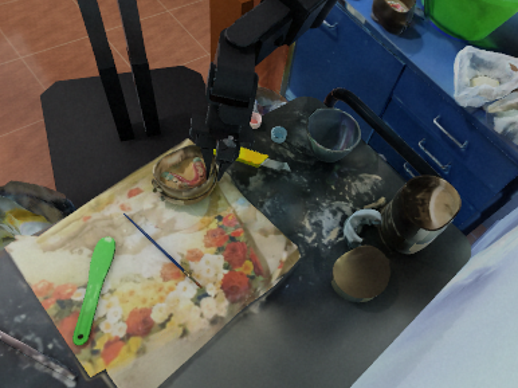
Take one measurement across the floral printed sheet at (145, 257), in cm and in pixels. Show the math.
Actual size ≈ 31.3 cm
Edges: (94, 198), (214, 335)
Apparent size = √((214 - 94)² + (335 - 198)²) = 182 px
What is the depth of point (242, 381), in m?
0.611
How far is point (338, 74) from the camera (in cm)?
132.4
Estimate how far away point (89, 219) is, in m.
0.682
